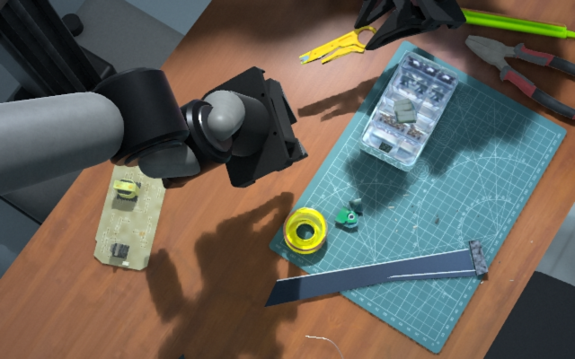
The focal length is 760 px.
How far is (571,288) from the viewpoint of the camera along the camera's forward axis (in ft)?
3.74

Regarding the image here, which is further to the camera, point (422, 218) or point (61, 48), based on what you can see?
point (61, 48)

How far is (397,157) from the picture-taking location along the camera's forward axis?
2.875ft

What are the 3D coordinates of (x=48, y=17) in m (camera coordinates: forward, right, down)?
(1.153, -0.362, -0.246)

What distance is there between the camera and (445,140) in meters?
0.88

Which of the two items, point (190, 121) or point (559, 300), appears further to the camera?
point (559, 300)

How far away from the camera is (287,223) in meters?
0.85

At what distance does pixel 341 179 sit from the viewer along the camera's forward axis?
876 mm

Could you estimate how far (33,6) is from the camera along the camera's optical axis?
1131mm

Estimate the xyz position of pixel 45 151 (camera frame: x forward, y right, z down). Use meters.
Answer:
(0.499, -0.159, -0.019)

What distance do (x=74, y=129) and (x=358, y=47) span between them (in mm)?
410

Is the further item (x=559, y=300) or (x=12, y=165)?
(x=559, y=300)

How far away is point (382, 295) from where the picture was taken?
838 millimetres

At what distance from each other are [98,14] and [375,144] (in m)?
0.88

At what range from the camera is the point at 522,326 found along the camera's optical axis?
1.12 meters

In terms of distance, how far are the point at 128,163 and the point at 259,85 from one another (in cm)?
19.0

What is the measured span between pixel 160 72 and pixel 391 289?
1.297 ft
